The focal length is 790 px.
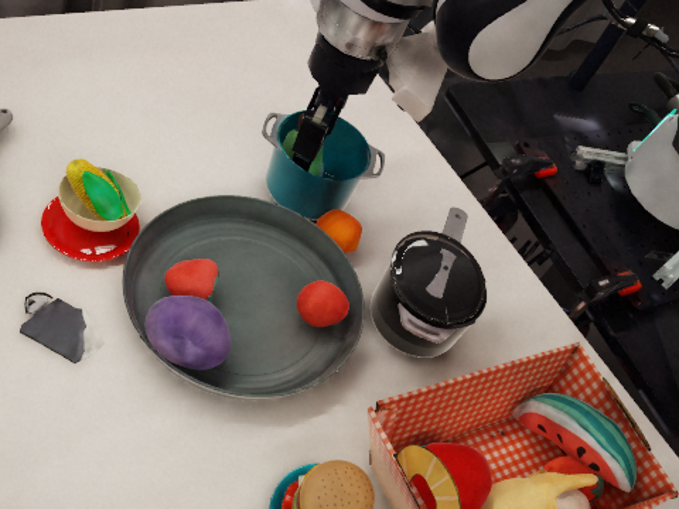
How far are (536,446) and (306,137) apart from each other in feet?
1.346

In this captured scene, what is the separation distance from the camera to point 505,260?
1014mm

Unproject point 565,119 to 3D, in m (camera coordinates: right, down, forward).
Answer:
(0.355, -0.213, 1.228)

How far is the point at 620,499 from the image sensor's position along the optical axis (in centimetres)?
78.9

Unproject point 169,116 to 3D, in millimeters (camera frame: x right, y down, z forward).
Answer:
(-209, -169, 983)

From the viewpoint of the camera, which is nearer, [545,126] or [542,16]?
[542,16]

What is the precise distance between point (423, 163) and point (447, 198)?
65 mm

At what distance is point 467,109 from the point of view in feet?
3.808

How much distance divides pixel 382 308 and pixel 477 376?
13.9 cm

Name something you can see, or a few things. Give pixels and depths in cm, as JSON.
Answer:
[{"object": "black pot", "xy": [402, 318], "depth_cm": 80.4}, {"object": "watermelon plush", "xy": [608, 460], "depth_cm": 74.9}]

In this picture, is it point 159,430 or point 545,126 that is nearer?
point 159,430

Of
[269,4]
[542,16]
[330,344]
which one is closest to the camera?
[542,16]

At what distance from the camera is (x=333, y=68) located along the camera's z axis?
2.619 ft

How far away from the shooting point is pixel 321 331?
0.846 m

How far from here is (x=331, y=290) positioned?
0.816 metres

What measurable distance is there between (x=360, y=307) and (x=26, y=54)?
20.15 inches

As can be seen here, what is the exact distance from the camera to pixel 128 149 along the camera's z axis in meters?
0.930

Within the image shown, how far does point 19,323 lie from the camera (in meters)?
0.756
